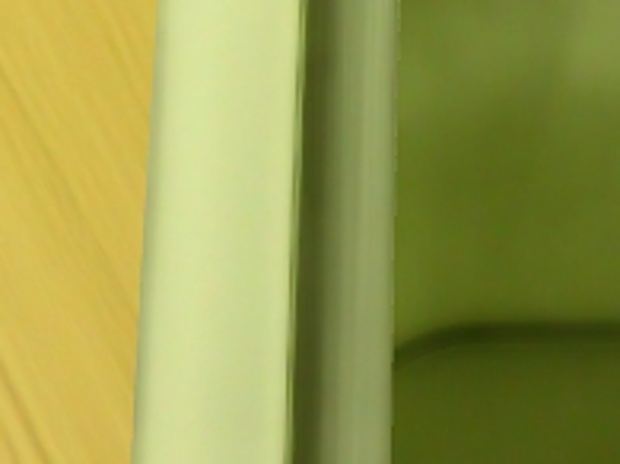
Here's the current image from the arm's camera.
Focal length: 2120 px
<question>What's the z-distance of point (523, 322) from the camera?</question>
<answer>15.4 inches</answer>
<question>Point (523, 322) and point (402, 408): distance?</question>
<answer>1.1 inches</answer>
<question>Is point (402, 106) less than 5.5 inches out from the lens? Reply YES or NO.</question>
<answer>NO</answer>
